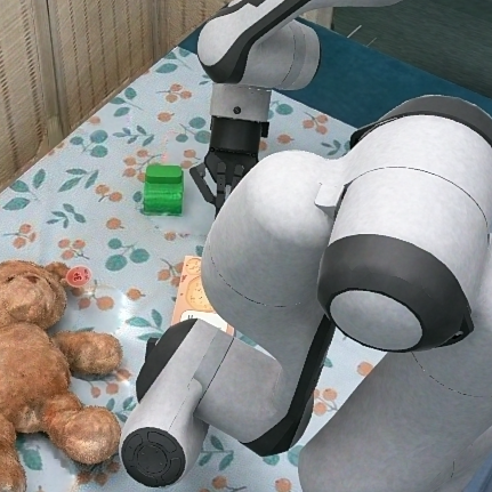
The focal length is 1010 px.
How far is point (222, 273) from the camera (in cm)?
86.4
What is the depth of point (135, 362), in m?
1.495
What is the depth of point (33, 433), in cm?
142.1
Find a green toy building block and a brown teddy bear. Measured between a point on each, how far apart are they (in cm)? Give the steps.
Green toy building block: pixel (169, 184), depth ~ 168.1 cm
Brown teddy bear: pixel (26, 402), depth ~ 138.1 cm
Offset in the image plane ~ 36.8 cm
Depth offset = 168.1 - 138.1 = 30.0 cm
Straight-line distance = sqrt(offset in the image plane**2 + depth offset**2) = sqrt(36.8**2 + 30.0**2) = 47.5 cm
